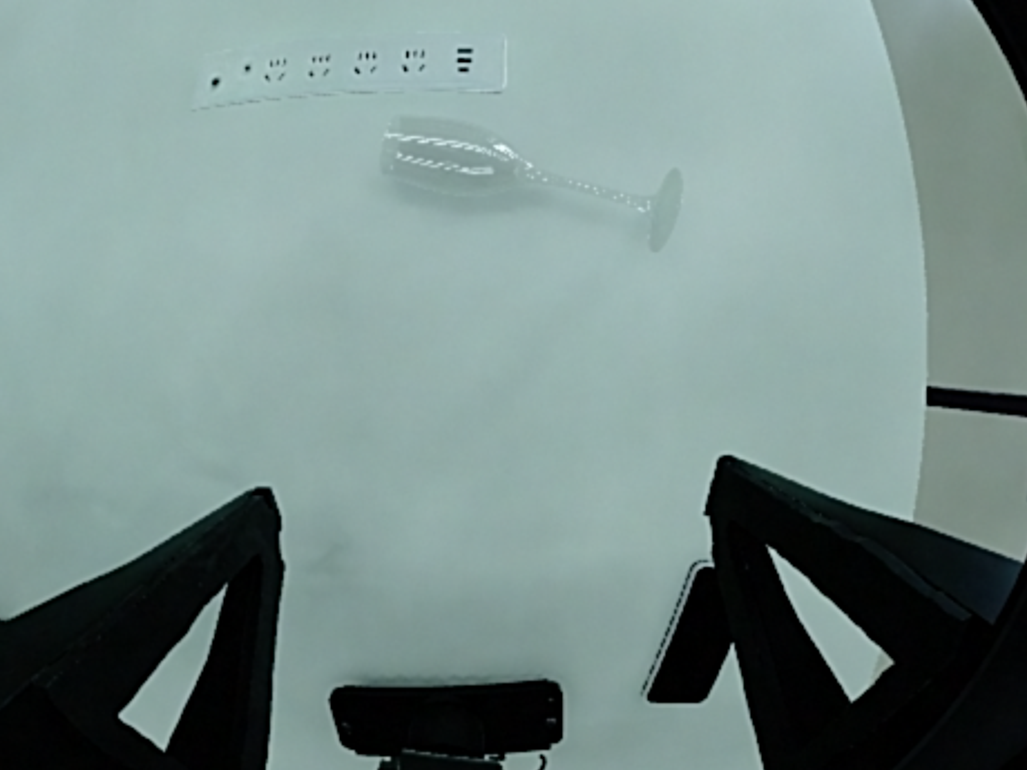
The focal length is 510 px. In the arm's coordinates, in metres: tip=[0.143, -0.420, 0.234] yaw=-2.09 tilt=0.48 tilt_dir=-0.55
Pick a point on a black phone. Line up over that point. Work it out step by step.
Black phone: at (699, 612)
Going straight down, the gripper lands at: (477, 391)
Error right in the picture ≈ 0.183 m
Error up in the picture ≈ -0.212 m
Picture right, in the arm's axes = (cos(yaw), sin(yaw)) = (cos(-2.09), sin(-2.09)) = (-0.496, -0.868)
Picture up, in the arm's axes = (-sin(yaw), cos(yaw)) = (0.868, -0.496)
Move = error right × picture right + error up × picture up = 0.183 × (-0.496, -0.868) + (-0.212) × (0.868, -0.496) = (-0.275, -0.054) m
Goal = tip + move = (0.143, -0.420) + (-0.275, -0.054) = (-0.132, -0.474) m
Length of the move = √((-0.275)² + (-0.054)²) = 0.280 m
Lined up to begin with (within 0.02 m)? 0.280 ≥ 0.02, so no
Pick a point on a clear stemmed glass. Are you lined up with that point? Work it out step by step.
Clear stemmed glass: at (434, 143)
Going straight down, the gripper lands at: (477, 391)
Error right in the picture ≈ -0.020 m
Error up in the picture ≈ 0.176 m
Picture right, in the arm's axes = (cos(yaw), sin(yaw)) = (cos(-2.09), sin(-2.09)) = (-0.496, -0.868)
Picture up, in the arm's axes = (-sin(yaw), cos(yaw)) = (0.868, -0.496)
Move = error right × picture right + error up × picture up = -0.020 × (-0.496, -0.868) + 0.176 × (0.868, -0.496) = (0.163, -0.070) m
Goal = tip + move = (0.143, -0.420) + (0.163, -0.070) = (0.306, -0.490) m
Length of the move = √(0.163² + (-0.070)²) = 0.177 m
Lined up (within 0.02 m)? 0.177 ≥ 0.02, so no
